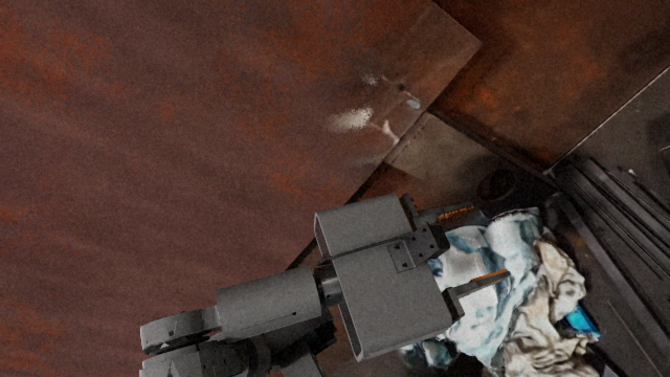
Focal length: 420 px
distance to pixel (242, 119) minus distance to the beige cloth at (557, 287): -8.4 centimeters.
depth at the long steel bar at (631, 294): 55.8 centimeters.
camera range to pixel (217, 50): 47.9 centimeters.
